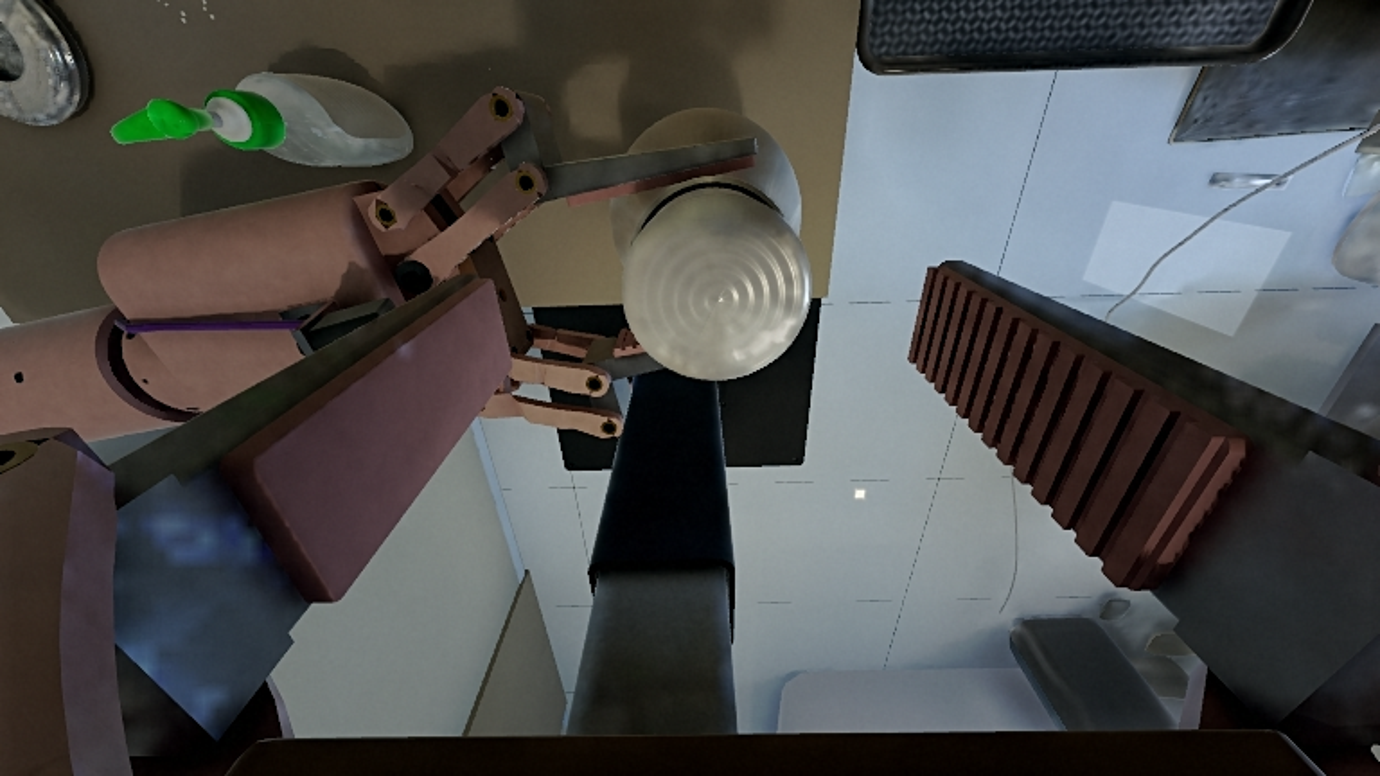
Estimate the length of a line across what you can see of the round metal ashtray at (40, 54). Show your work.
Actual span: about 8.5 cm
Edge pixels: (40, 5), (40, 125)
Span in pixels = 125 - 5 = 120 px
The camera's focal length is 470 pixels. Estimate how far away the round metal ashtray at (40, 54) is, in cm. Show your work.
Depth = focal length * actual span / span in pixels = 470 * 8.5 / 120 = 33.3 cm
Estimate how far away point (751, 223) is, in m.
0.105
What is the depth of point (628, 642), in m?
0.378
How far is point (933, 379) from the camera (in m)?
0.087
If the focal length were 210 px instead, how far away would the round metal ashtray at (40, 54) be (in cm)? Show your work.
Depth = focal length * actual span / span in pixels = 210 * 8.5 / 120 = 14.9 cm
